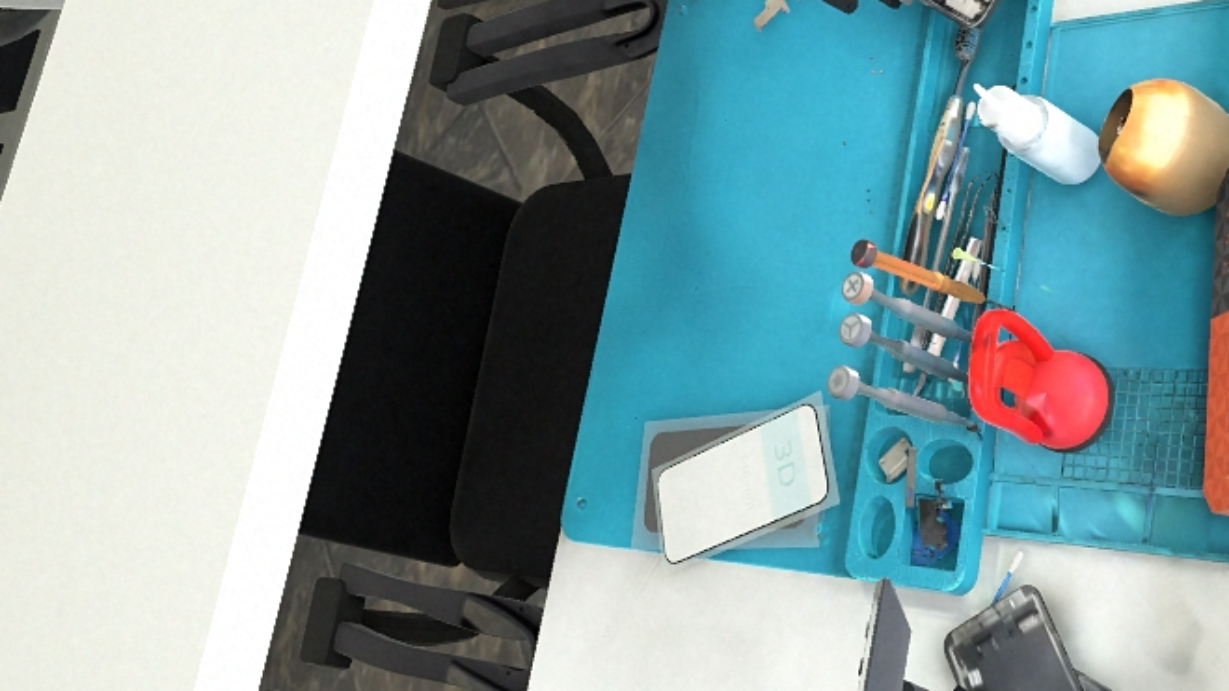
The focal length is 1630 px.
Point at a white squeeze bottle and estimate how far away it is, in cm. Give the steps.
Position in the image: (1073, 164)
Opposite edges: (1037, 168), (1070, 115)
Size in pixels = √((1070 − 1037)² + (168 − 115)²) = 62 px
Real size ≈ 3.7 cm
Depth = focal length × real size / size in pixels = 1630 × 3.7 / 62 = 97.3 cm
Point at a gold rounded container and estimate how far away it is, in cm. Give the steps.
Position in the image: (1177, 166)
Opposite edges: (1109, 110), (1223, 178)
Size in pixels = √((1223 − 1109)² + (178 − 110)²) = 133 px
Real size ≈ 7.4 cm
Depth = focal length × real size / size in pixels = 1630 × 7.4 / 133 = 90.7 cm
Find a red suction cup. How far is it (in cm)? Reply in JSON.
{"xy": [1041, 377], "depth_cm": 92.8}
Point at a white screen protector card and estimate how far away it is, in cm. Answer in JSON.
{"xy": [706, 498], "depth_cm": 109.5}
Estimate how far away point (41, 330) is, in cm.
47.8
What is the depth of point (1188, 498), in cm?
86.9
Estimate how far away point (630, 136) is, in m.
2.570
